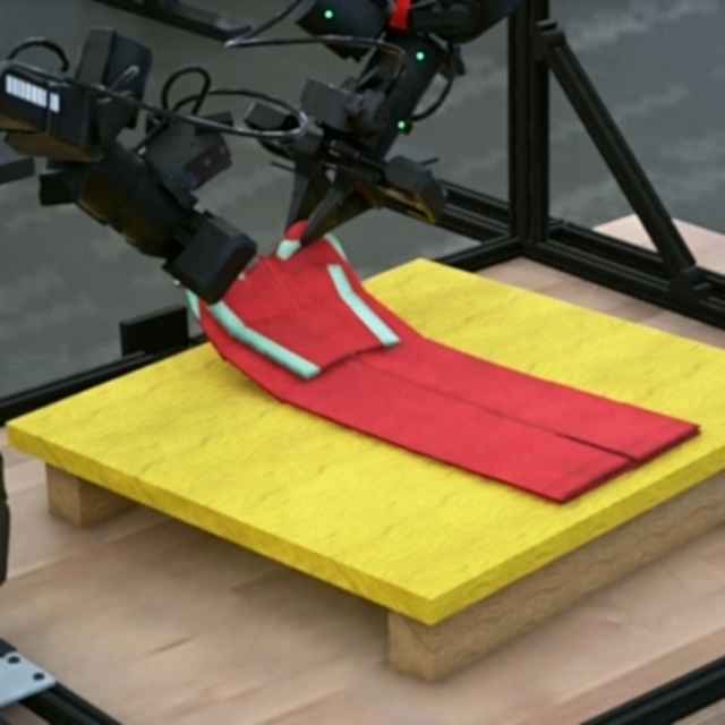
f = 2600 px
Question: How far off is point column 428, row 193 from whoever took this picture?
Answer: about 2.16 metres

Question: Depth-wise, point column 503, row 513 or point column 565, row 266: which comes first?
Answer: point column 503, row 513

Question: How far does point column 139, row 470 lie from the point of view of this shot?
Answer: about 1.97 metres

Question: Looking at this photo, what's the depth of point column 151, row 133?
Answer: about 2.06 metres

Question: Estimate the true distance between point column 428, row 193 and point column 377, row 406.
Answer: about 0.22 metres

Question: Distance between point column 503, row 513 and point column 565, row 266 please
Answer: about 0.71 metres

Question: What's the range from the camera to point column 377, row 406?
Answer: about 2.04 metres

